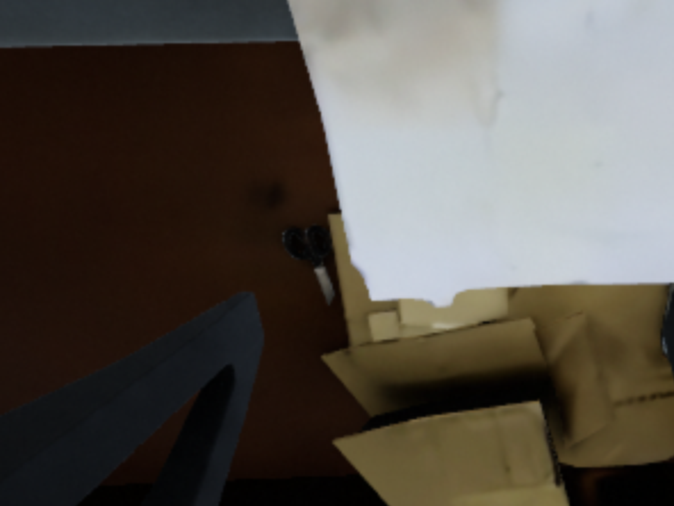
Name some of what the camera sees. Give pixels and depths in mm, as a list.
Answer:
- brown cardboard sheet (401, 361): 1025 mm

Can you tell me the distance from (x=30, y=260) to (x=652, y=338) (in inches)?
42.68

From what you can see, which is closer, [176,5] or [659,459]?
[176,5]

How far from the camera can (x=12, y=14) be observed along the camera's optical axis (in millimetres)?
574

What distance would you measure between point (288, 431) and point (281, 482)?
0.15m

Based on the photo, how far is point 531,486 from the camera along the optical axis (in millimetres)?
852

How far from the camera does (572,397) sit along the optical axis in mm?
996

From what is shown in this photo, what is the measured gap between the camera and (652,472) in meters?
1.08

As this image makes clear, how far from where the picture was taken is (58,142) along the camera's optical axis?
90.5cm

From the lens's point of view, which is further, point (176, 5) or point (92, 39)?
point (92, 39)

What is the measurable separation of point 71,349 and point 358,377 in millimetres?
524

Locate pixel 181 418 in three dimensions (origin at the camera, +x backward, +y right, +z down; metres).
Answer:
(-1.248, -0.261, 0.312)

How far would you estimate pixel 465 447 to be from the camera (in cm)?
86.6

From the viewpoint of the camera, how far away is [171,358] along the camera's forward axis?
94 millimetres

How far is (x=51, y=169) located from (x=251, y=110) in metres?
0.33

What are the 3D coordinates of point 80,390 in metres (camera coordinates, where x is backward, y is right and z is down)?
(-0.086, -0.030, 0.017)

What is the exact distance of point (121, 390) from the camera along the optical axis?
0.08m

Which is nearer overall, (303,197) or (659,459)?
(303,197)
